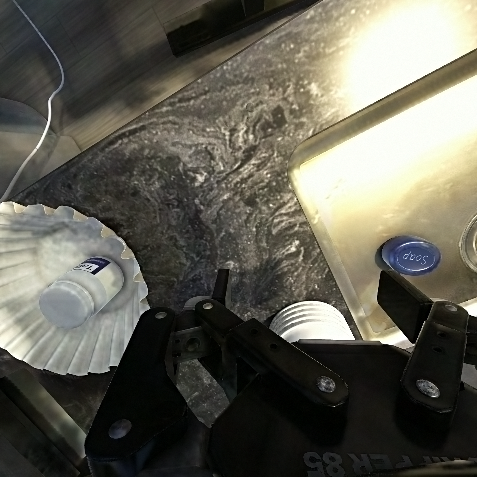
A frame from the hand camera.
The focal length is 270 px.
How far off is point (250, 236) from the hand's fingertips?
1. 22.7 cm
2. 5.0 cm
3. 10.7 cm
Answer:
3.
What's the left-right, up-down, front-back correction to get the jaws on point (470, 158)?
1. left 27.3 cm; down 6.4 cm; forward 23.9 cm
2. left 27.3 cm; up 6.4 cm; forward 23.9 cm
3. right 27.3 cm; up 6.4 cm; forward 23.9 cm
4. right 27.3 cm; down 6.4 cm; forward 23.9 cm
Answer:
3.
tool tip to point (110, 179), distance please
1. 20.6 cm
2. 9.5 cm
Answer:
1.
